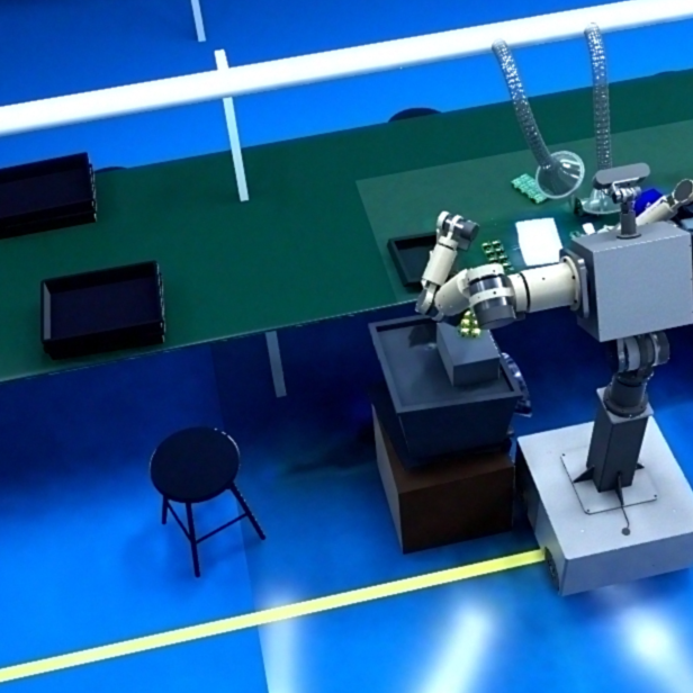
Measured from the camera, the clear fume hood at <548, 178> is 3.65 m away.
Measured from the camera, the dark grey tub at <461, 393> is 3.42 m away.
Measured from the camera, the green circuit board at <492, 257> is 3.69 m away.
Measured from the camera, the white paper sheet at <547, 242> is 3.74 m away.
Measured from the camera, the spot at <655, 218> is 3.29 m away.
